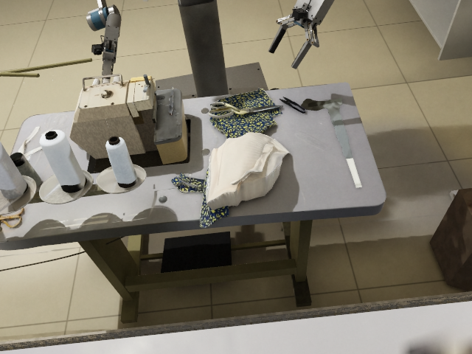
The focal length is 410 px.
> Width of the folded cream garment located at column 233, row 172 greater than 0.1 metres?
yes
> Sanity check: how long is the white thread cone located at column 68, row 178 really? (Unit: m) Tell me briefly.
It comes to about 0.162 metres.
